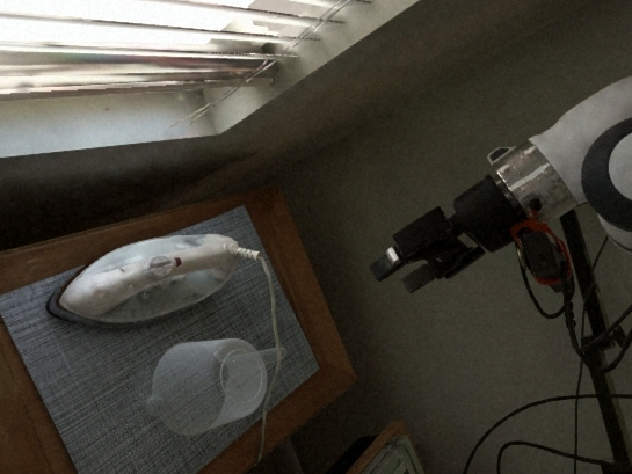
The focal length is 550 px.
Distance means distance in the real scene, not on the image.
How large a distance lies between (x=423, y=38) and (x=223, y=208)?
1.440 ft

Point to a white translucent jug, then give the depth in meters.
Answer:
(188, 372), 0.736 meters

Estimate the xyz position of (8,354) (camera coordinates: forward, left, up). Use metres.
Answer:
(0.662, 0.362, -0.138)

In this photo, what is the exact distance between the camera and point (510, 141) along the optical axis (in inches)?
41.96

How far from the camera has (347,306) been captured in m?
1.41

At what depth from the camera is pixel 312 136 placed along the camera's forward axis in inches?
45.24

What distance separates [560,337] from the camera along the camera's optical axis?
3.592 feet

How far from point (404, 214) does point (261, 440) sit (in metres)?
0.61

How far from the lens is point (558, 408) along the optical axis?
3.713 feet

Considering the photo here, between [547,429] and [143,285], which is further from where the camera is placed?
[547,429]

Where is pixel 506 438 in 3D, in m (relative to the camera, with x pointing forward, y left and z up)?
(1.221, -0.428, -0.454)

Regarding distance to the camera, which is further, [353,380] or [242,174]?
[242,174]

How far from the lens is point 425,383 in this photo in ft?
4.33

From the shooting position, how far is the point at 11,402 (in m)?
0.65

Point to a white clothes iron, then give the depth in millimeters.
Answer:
(173, 261), 709 millimeters

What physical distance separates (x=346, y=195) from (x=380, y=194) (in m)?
0.10

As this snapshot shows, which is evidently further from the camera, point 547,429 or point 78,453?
point 547,429

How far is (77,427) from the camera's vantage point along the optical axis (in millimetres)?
687

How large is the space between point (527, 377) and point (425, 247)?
722 mm
